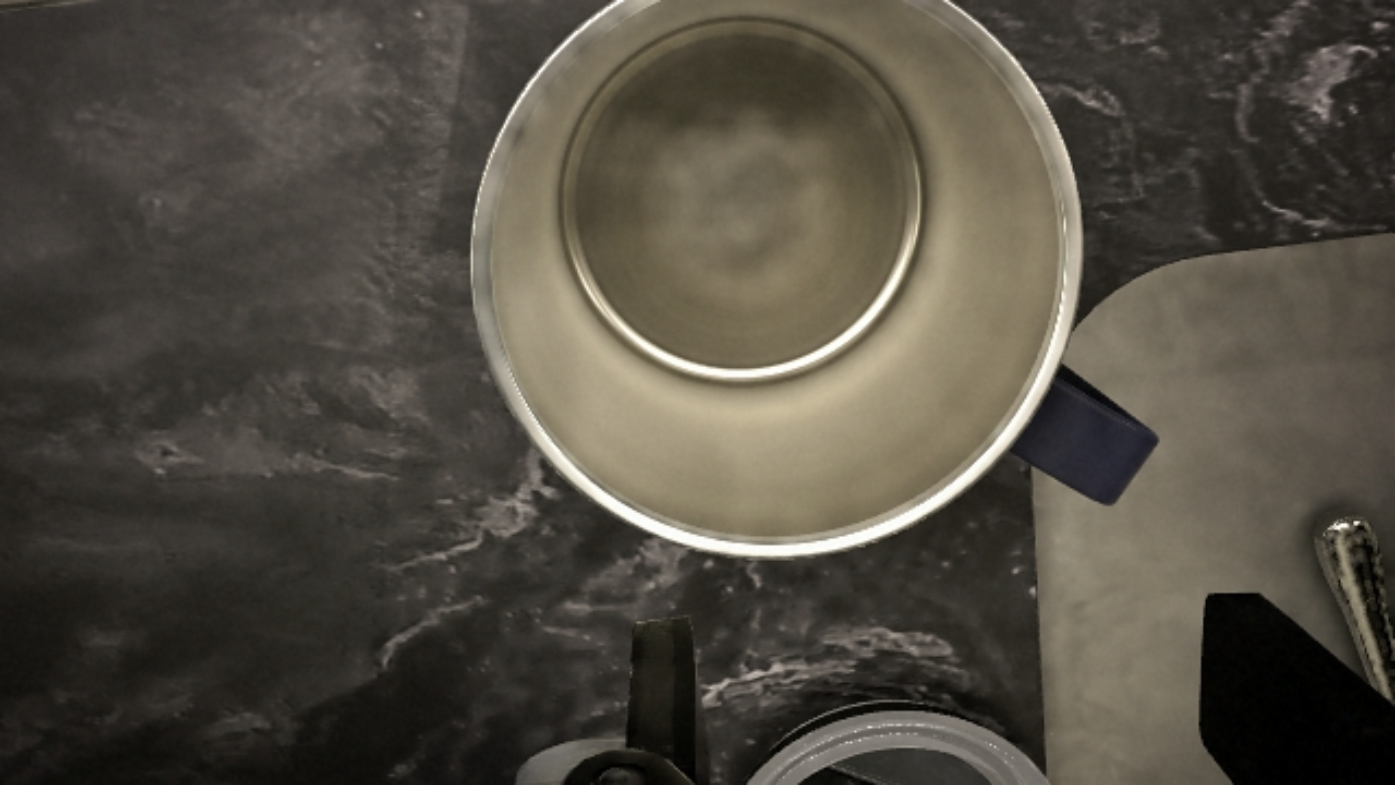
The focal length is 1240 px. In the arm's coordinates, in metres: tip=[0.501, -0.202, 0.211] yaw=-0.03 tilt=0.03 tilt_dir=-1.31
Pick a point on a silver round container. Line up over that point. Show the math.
Silver round container: pixel (748, 328)
Spot straight below the gripper: (822, 406)
Gap right in the picture: about -0.018 m
Gap up in the picture: about 0.023 m
Picture right, in the arm's axes = (cos(yaw), sin(yaw)) = (cos(-0.03), sin(-0.03)) = (1.000, -0.030)
Picture up, in the arm's axes = (-sin(yaw), cos(yaw)) = (0.030, 1.000)
Move = gap right * picture right + gap up * picture up = -0.018 * (1.000, -0.030) + 0.023 * (0.030, 1.000) = (-0.017, 0.024) m
Goal = tip + move = (0.501, -0.202) + (-0.017, 0.024) = (0.484, -0.178) m
Distance to move = sqrt((-0.017)^2 + 0.024^2) = 0.029 m
Lined up already (within 0.02 m)? 0.029 >= 0.02, so no
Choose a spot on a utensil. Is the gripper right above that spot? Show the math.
Utensil: pixel (1359, 557)
Spot straight below the gripper: (822, 406)
Gap right in the picture: about 0.211 m
Gap up in the picture: about -0.106 m
Picture right, in the arm's axes = (cos(yaw), sin(yaw)) = (cos(-0.03), sin(-0.03)) = (1.000, -0.030)
Picture up, in the arm's axes = (-sin(yaw), cos(yaw)) = (0.030, 1.000)
Move = gap right * picture right + gap up * picture up = 0.211 * (1.000, -0.030) + (-0.106) * (0.030, 1.000) = (0.208, -0.112) m
Goal = tip + move = (0.501, -0.202) + (0.208, -0.112) = (0.709, -0.314) m
Distance to move = sqrt(0.208^2 + (-0.112)^2) = 0.236 m
Lined up (within 0.02 m)? 0.236 >= 0.02, so no
